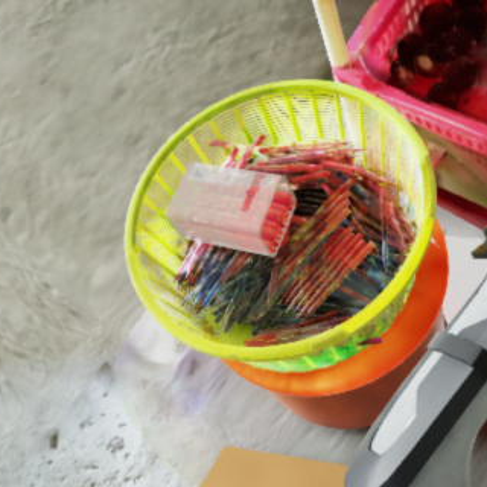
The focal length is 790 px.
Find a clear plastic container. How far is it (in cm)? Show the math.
Pixel: (238, 204)
Opposite edges: (223, 246), (239, 169)
Apparent span = √((239 − 223)² + (246 − 169)²) = 79 px
Real span ≈ 10.8 cm
Depth = focal length × real span ÷ apparent span = 790 × 10.8 ÷ 79 = 108.0 cm
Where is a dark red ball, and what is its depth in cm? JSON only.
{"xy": [463, 66], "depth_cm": 117.3}
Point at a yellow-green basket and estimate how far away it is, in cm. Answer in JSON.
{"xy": [233, 340], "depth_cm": 113.0}
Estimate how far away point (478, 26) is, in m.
1.217
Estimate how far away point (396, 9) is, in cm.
122.9
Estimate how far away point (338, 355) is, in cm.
101.6
